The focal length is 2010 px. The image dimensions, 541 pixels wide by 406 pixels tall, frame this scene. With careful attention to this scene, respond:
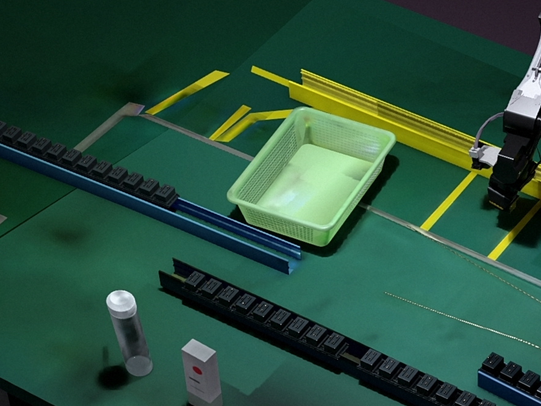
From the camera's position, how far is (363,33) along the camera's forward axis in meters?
4.912

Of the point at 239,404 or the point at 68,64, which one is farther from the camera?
the point at 68,64

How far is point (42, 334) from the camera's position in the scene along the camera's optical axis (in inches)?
166.66

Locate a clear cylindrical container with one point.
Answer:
(122, 323)

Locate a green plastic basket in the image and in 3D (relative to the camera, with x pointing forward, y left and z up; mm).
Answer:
[308, 166], at (4562, -86, 82)

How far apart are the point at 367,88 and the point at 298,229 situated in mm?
545

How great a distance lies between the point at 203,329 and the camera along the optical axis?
421.3 cm

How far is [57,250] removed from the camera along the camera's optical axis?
4420mm

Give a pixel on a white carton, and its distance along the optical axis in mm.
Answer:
(204, 393), 3997 mm

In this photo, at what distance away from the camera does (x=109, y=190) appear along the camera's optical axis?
450.3 centimetres

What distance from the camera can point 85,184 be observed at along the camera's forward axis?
454.2 cm

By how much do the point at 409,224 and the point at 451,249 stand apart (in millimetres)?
120

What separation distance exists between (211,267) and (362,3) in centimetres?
98.1

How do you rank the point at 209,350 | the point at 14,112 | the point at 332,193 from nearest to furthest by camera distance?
the point at 209,350, the point at 332,193, the point at 14,112

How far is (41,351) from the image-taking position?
165.27 inches

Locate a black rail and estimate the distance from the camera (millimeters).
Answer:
[290, 322], 4141 millimeters

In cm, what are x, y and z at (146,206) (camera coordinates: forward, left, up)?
(446.2, 27.6, -0.8)

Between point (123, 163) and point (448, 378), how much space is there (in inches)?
39.26

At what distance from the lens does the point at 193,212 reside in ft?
14.644

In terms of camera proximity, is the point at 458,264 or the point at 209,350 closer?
the point at 209,350

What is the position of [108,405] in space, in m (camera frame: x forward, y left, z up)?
(4.073, 0.329, -0.411)
